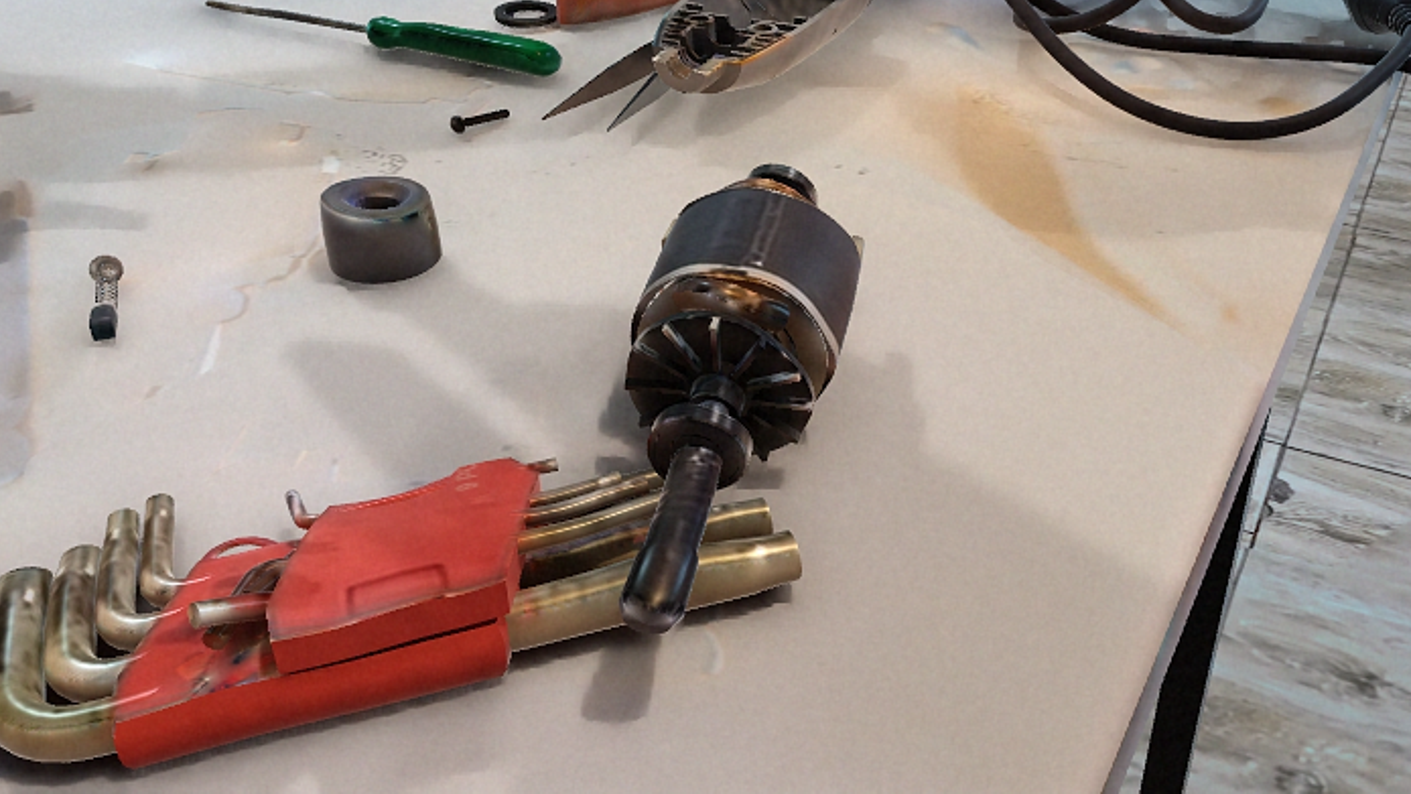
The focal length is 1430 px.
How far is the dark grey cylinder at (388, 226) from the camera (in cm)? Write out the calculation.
Real size ≈ 2.6 cm
Opposite edges: (322, 238), (436, 219)
Size in the image = √((436 − 322)² + (238 − 219)²) = 116 px
Depth = focal length × real size ÷ size in the image = 1430 × 2.6 ÷ 116 = 32.1 cm
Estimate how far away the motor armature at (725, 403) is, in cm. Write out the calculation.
Real size ≈ 3.5 cm
Opposite edges: (627, 366), (801, 432)
Size in the image = √((801 − 627)² + (432 − 366)²) = 186 px
Depth = focal length × real size ÷ size in the image = 1430 × 3.5 ÷ 186 = 26.9 cm
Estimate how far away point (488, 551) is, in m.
0.225
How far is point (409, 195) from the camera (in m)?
0.339
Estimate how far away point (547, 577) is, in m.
0.237
